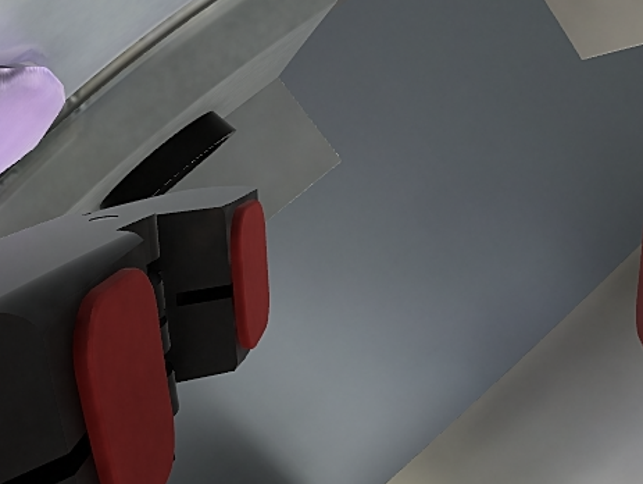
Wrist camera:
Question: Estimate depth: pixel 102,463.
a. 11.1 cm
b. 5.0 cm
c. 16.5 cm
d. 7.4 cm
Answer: d.

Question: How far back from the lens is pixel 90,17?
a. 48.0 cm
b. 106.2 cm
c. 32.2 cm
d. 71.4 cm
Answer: c.

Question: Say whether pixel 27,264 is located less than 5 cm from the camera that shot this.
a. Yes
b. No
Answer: b.

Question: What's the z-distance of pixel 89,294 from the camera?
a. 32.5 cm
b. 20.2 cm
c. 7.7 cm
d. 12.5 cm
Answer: c.

